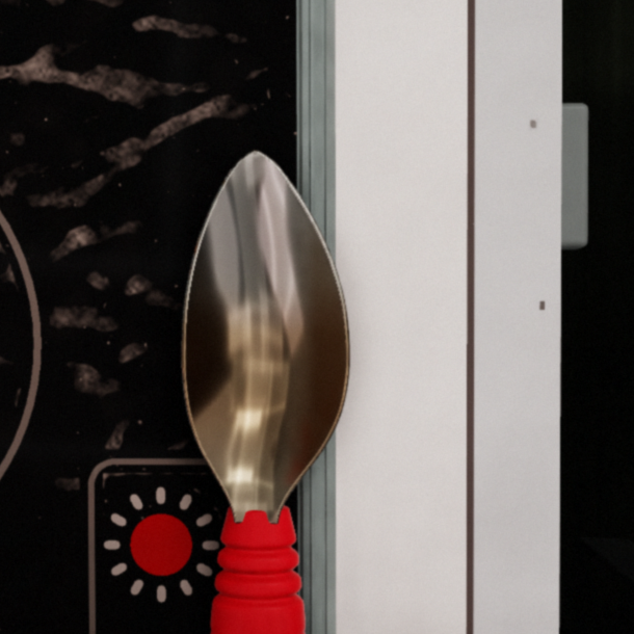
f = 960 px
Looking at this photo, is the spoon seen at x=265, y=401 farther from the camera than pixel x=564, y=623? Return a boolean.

False

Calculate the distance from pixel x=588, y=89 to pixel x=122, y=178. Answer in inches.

Roughly 23 inches

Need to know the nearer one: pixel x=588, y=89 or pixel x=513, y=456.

Pixel x=513, y=456

